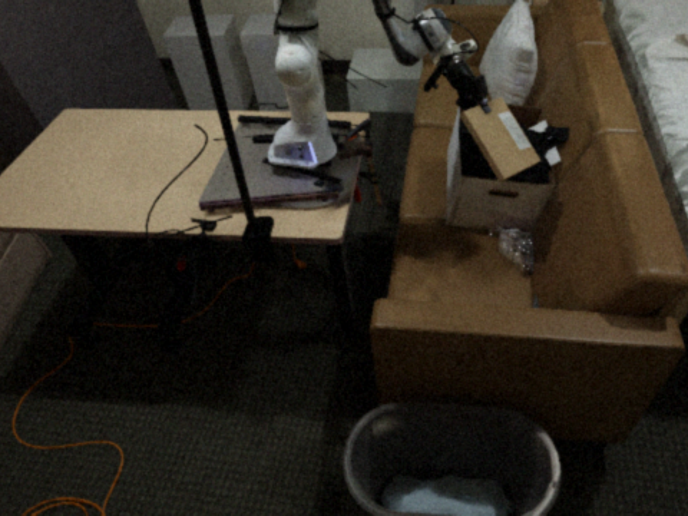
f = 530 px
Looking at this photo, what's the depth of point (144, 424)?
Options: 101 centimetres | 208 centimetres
208 centimetres
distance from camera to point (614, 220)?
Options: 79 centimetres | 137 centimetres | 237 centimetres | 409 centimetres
137 centimetres
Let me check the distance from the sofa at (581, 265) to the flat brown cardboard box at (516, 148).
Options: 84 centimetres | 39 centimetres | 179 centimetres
39 centimetres
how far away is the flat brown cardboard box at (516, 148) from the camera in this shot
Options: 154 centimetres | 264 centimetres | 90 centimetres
154 centimetres
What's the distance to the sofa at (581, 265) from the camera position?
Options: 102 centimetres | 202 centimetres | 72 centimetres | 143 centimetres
143 centimetres
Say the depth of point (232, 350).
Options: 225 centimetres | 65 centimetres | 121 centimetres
225 centimetres
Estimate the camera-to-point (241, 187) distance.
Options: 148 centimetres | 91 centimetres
148 centimetres
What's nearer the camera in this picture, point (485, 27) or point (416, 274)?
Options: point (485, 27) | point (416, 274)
point (416, 274)
